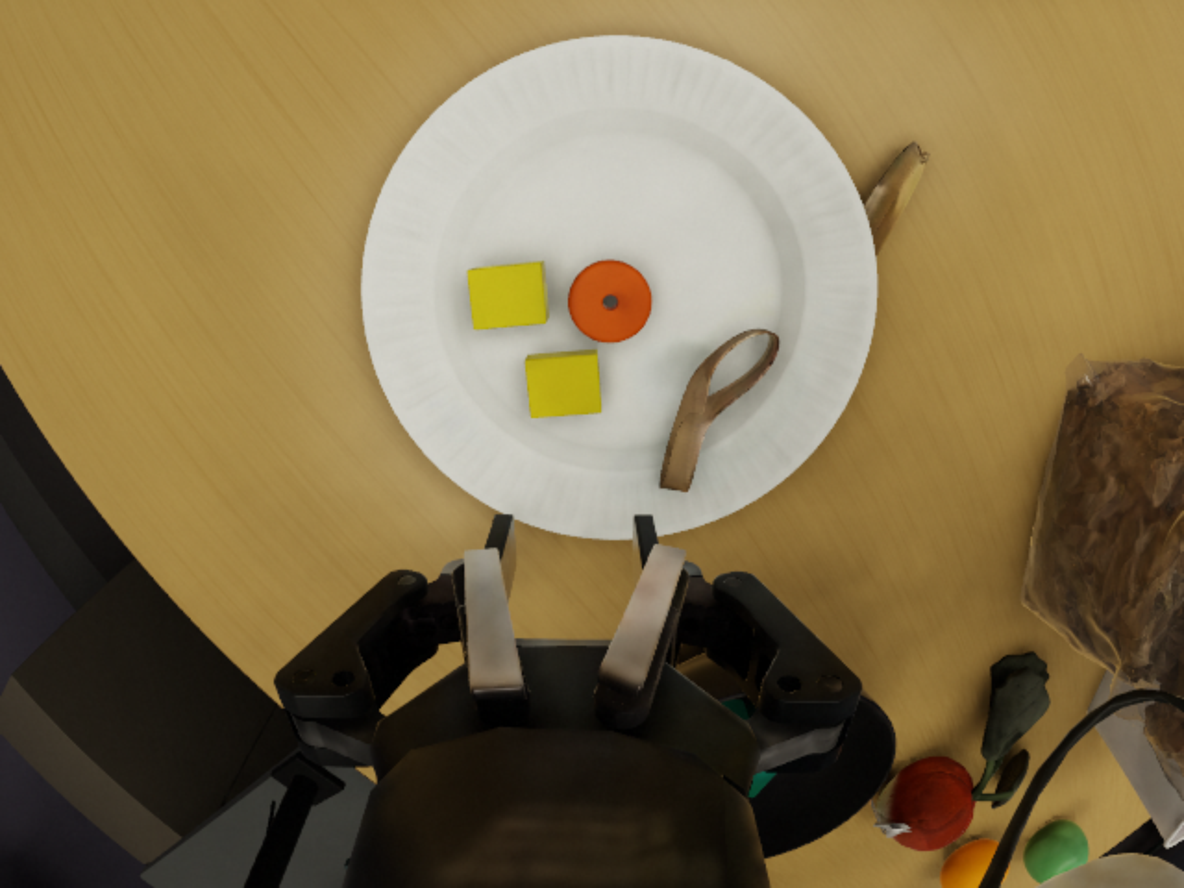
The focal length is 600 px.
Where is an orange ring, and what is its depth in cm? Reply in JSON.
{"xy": [596, 282], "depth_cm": 24.5}
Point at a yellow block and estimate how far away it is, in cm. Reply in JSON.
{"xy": [578, 387], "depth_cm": 26.0}
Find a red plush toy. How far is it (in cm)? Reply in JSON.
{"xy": [937, 790], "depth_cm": 32.9}
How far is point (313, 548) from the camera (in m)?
0.308
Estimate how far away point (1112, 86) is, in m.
0.206
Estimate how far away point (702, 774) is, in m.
0.084
